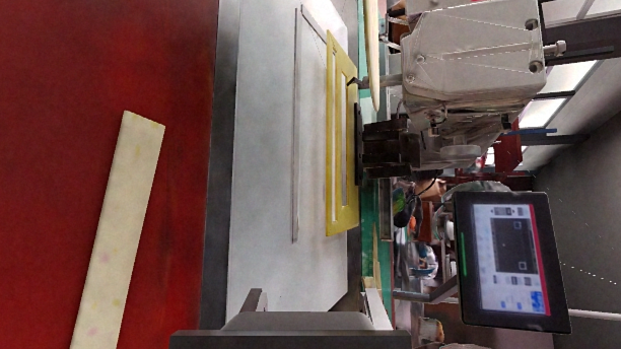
If the end effector wanted to touch the cream strip located at 128,155, how should it shift along each of its own axes, in cm? Round it. Positive means right and down and forward.
=> (-10, -5, +5)
The surface at 17,57 is the target. How far do I shift sideways and vertically to align, in cm? Round it. Positive means right and down.
=> (-12, -10)
Camera view: the surface at 68,331 left or right of the gripper?
=> left
Determine the axial distance between the fingertips and the surface at 68,331. (Unit: cm) Round it.
=> 1
Is the surface at 334,241 less than 70 centimeters from the gripper's fingertips? Reply YES or NO.
=> YES.
In the tool frame, what's the up-or-down component of the offset to the surface at 68,331 from the tool axis, in cm? Round it. Use signs: + is down.
=> +2
